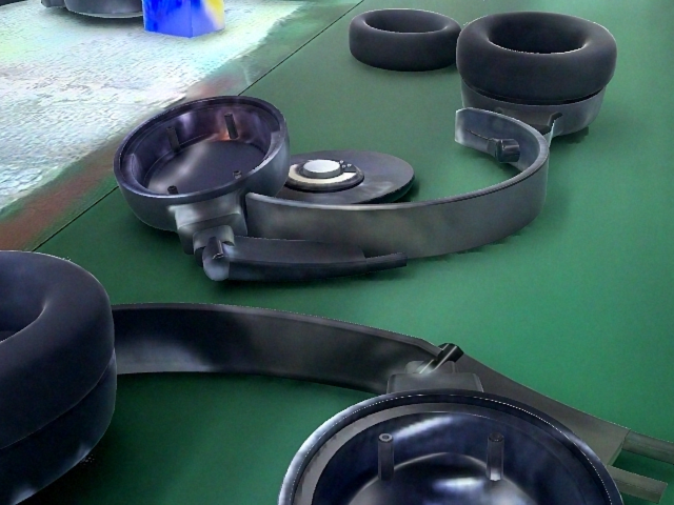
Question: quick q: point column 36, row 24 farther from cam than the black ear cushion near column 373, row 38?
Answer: yes

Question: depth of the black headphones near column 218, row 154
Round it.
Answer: 21 in

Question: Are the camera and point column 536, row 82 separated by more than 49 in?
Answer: no

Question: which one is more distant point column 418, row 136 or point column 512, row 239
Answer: point column 418, row 136

